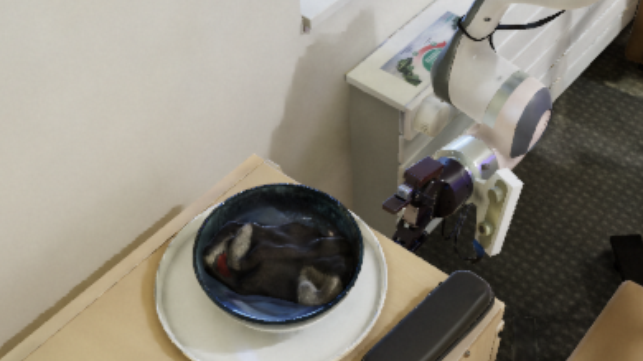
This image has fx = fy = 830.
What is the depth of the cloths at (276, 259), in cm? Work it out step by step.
Actual size ≈ 16.2 cm
Endpoints: (204, 248), (351, 272)
Size in the image = √((351 - 204)² + (272 - 248)²) = 149 px
Distance from the camera = focal length × actual size / size in the image = 830 × 16.2 / 149 = 90.2 cm
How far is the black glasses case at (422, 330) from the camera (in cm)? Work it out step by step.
Actual size ≈ 6.1 cm
Endpoints: (407, 314), (446, 355)
Size in the image = √((446 - 407)² + (355 - 314)²) = 57 px
Distance from the camera = focal length × actual size / size in the image = 830 × 6.1 / 57 = 88.8 cm
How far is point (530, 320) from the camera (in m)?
1.803
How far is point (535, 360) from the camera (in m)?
1.741
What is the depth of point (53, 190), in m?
0.992
